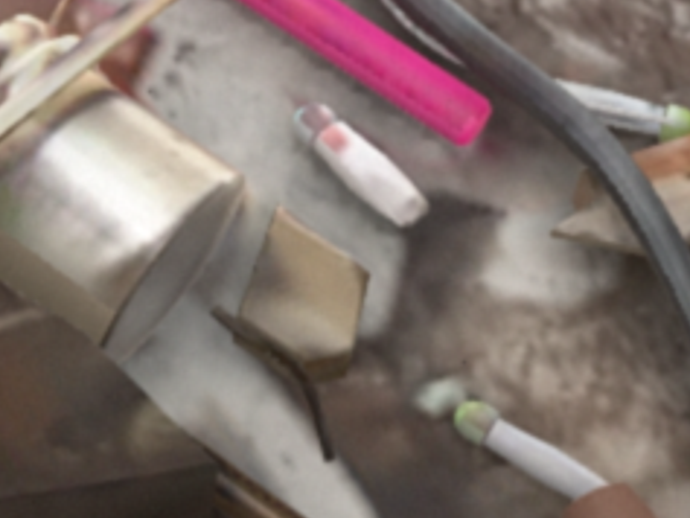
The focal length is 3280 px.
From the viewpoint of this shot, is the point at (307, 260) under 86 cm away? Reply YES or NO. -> YES
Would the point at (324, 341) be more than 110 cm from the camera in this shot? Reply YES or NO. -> NO
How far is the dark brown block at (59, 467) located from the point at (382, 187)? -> around 7.5 cm
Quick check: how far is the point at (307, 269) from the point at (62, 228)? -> around 4.2 cm
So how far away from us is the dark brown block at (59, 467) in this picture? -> around 41.8 cm
